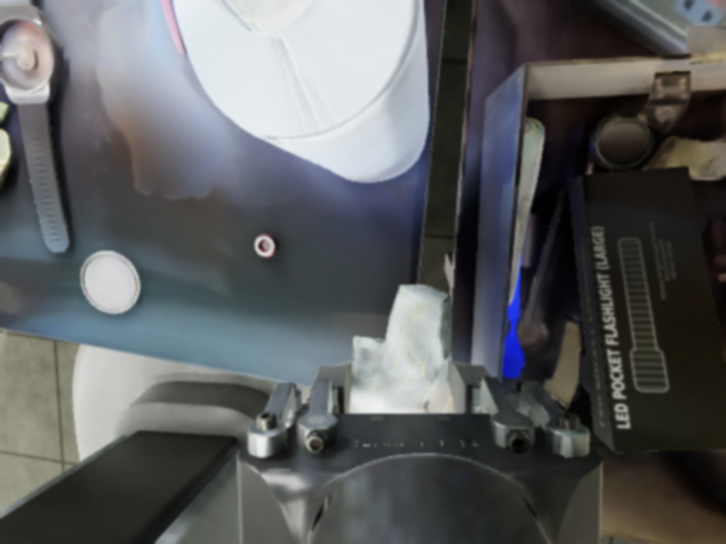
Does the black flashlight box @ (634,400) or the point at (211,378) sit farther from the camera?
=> point at (211,378)
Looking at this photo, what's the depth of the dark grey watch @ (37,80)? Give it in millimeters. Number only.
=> 283
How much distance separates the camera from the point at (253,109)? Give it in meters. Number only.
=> 0.116
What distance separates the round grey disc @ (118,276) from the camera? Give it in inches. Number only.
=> 12.0
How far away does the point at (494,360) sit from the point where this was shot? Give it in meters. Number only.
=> 0.318
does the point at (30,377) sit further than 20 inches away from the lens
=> yes
